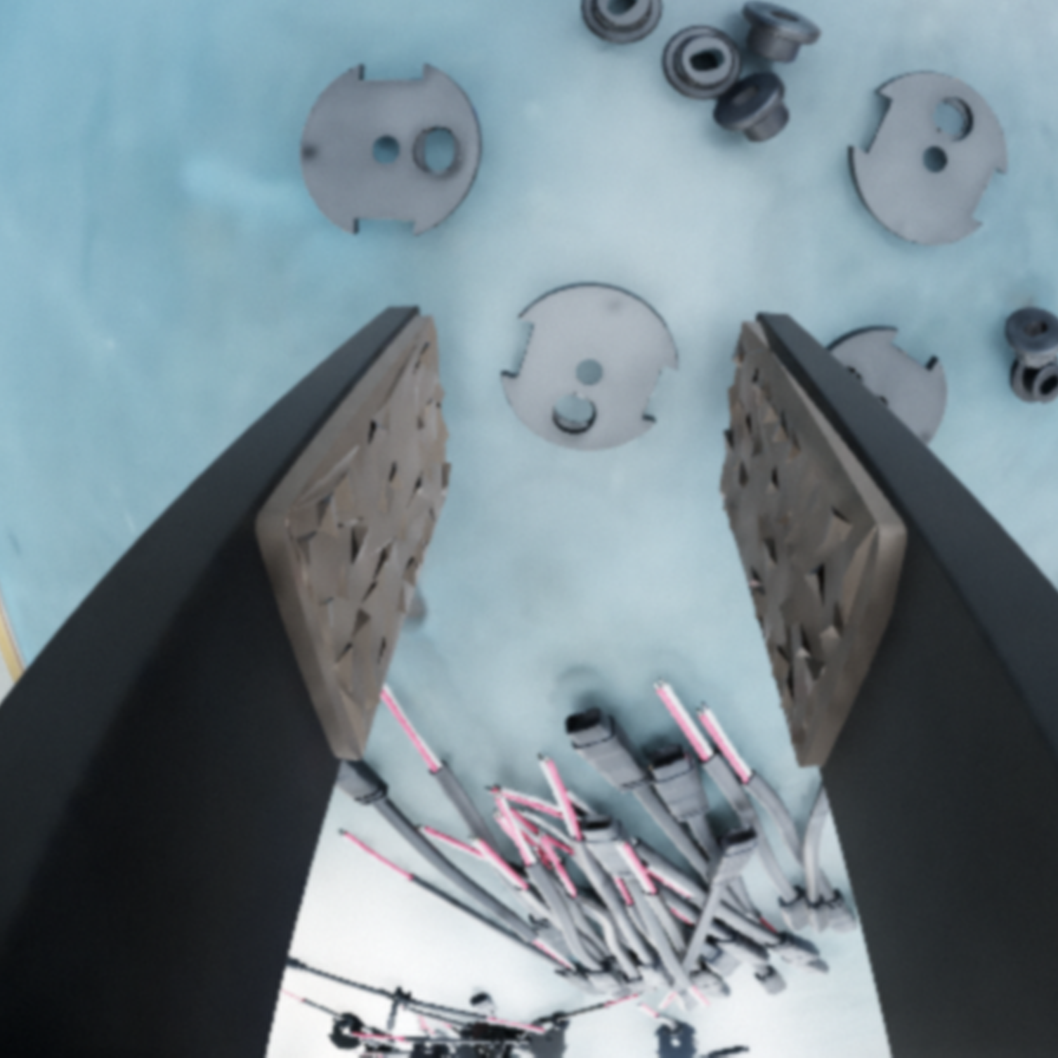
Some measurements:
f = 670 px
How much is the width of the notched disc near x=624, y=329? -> 1.8 cm.
